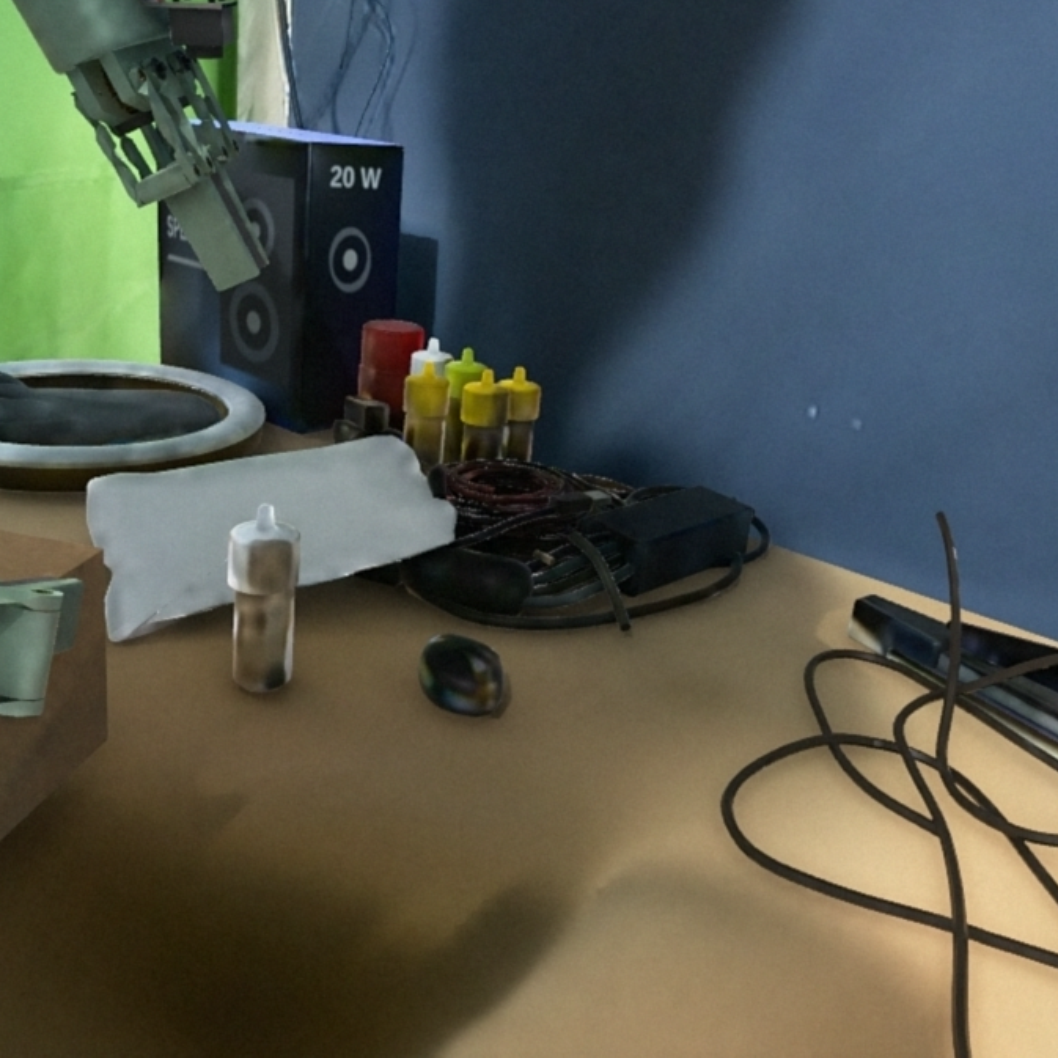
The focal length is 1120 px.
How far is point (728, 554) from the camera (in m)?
0.681
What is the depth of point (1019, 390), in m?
0.678
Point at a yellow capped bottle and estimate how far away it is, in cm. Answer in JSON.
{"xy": [492, 414], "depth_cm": 73.0}
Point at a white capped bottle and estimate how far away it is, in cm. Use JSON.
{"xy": [272, 571], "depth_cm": 46.9}
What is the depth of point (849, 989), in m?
0.356
